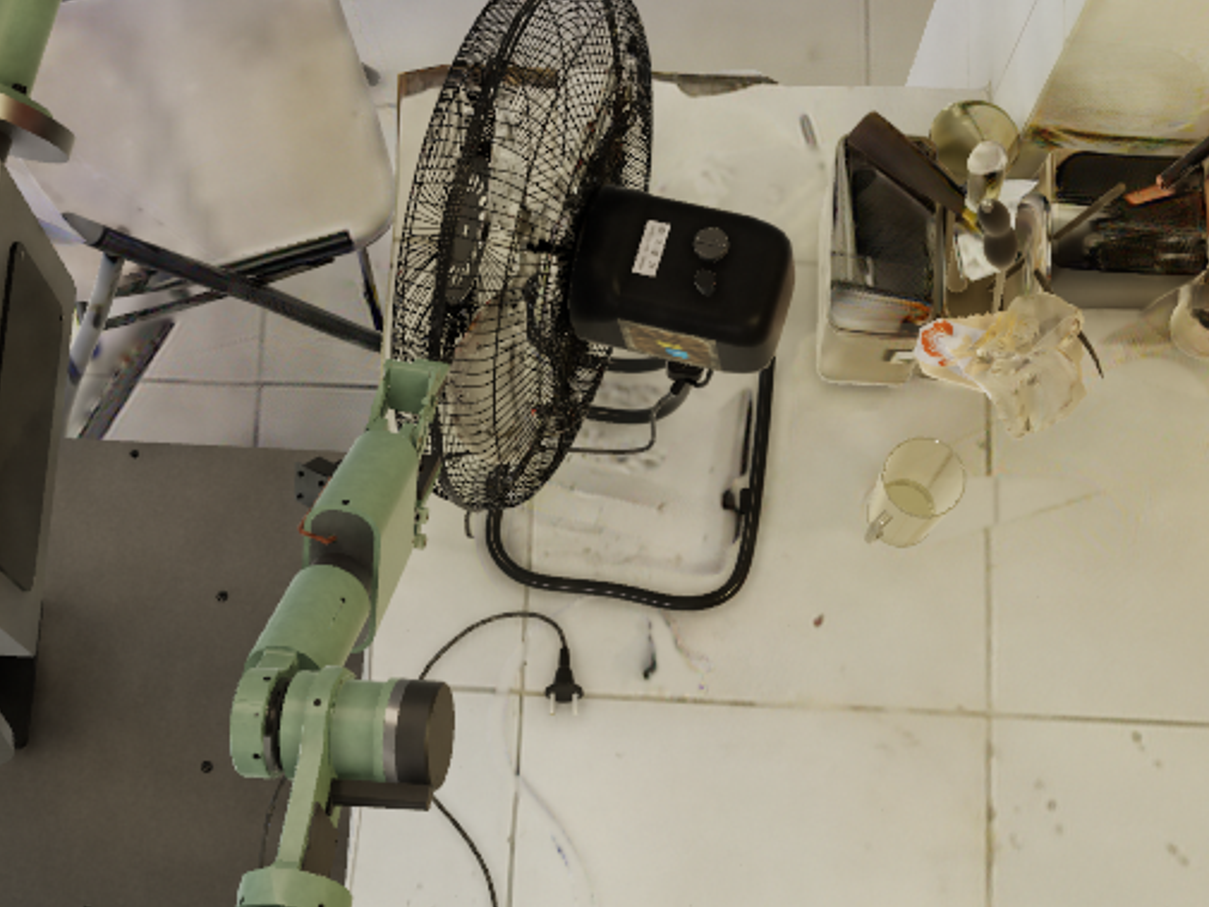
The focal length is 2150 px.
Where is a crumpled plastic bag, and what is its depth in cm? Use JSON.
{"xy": [1042, 333], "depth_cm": 168.9}
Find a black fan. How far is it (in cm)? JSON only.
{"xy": [733, 302], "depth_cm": 154.0}
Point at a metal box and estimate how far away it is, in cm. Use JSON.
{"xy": [886, 302], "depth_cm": 172.4}
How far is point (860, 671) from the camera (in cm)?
183.0
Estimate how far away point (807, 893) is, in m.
1.780
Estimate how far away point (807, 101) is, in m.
1.962
